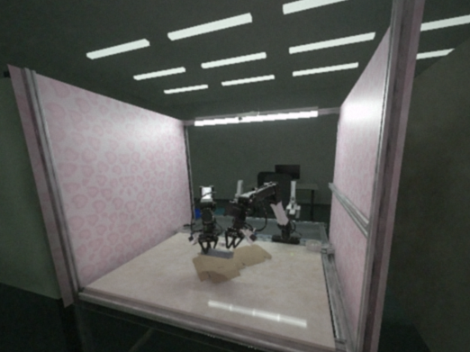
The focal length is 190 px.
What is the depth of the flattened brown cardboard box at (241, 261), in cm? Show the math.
True span ≈ 44.2 cm
Endpoints: (195, 269), (271, 257)
Apparent span = √((271 - 195)² + (269 - 257)²) = 77 px
Distance from the camera = focal length · true span / apparent span = 190 · 44.2 / 77 = 109.1 cm
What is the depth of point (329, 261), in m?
1.184
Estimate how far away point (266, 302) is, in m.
0.780
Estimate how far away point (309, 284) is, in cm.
88.8
